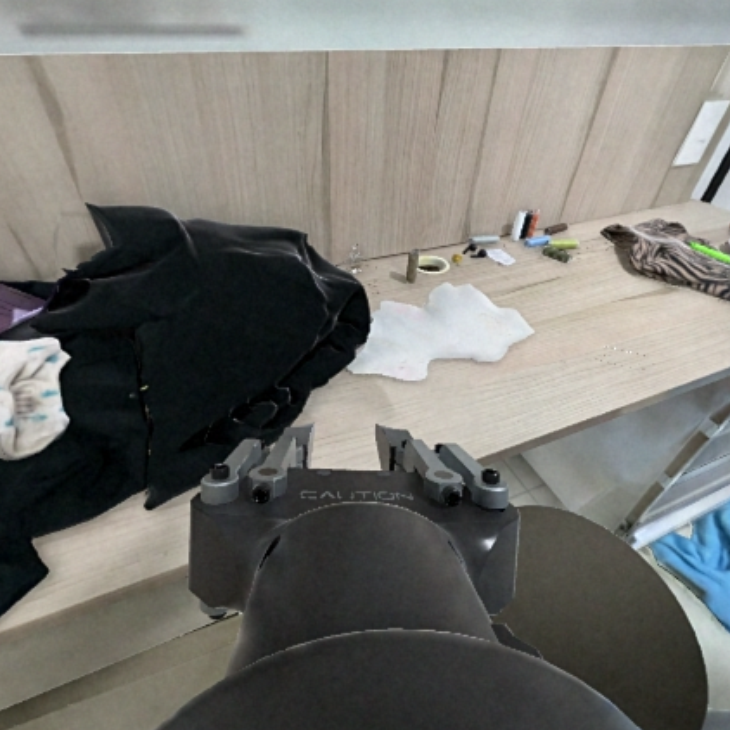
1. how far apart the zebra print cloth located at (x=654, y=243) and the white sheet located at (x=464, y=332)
I'd say 19.0 inches.
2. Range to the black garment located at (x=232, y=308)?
About 18.1 inches.
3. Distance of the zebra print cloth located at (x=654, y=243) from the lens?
Estimated at 30.4 inches.
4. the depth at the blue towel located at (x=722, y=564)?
It's 42.7 inches away.
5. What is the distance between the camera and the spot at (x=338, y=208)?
Estimated at 26.7 inches.
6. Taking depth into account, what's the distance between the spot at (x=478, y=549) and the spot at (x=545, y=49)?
Looks like 32.7 inches.
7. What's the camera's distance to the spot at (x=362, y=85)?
I'd say 22.3 inches.
